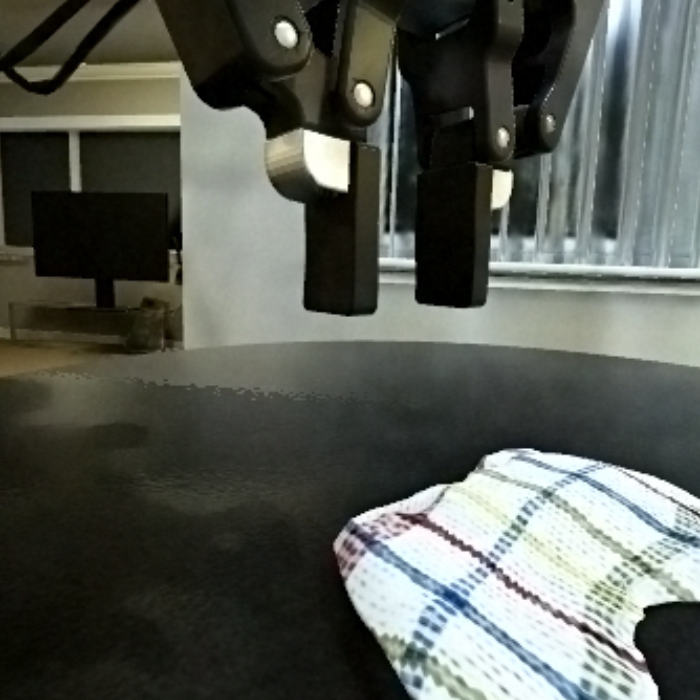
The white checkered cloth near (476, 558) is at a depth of 19.3 centimeters.
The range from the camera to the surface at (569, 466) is 26.7 centimeters.
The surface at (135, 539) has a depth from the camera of 23.8 centimeters.
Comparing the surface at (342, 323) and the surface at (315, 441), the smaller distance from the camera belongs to the surface at (315, 441).
